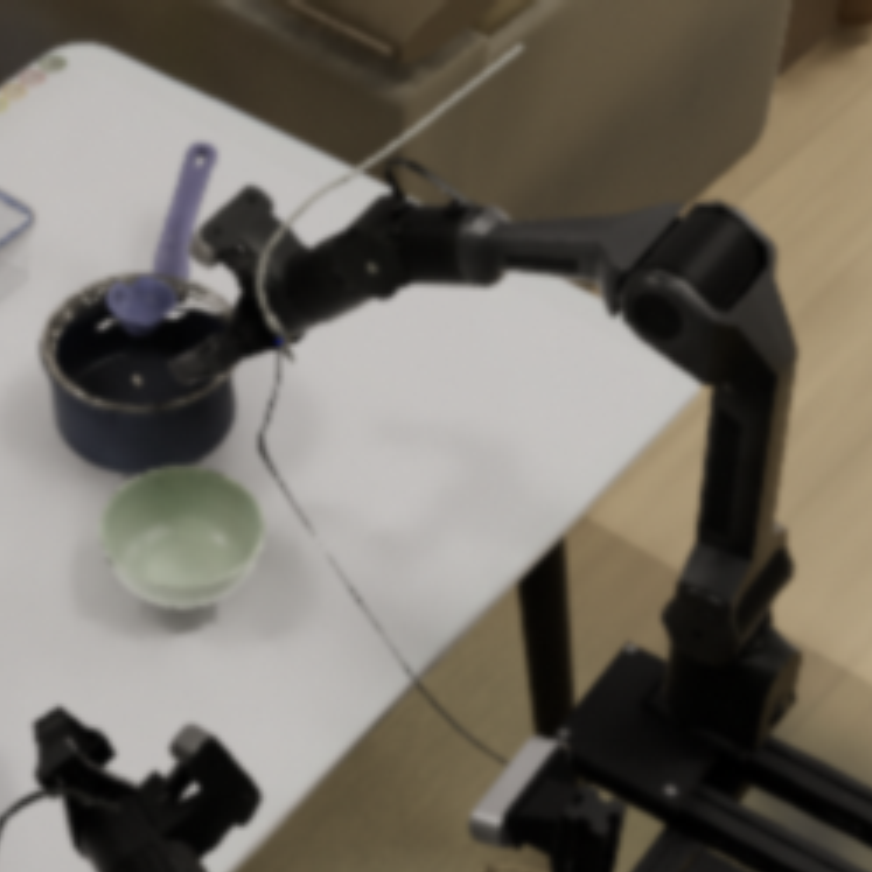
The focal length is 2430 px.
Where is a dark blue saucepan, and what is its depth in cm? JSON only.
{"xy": [96, 428], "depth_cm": 200.1}
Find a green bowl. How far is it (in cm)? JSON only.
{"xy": [173, 523], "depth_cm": 198.5}
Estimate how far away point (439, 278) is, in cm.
171.4
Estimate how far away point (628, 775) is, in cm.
185.6
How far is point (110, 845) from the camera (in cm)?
154.2
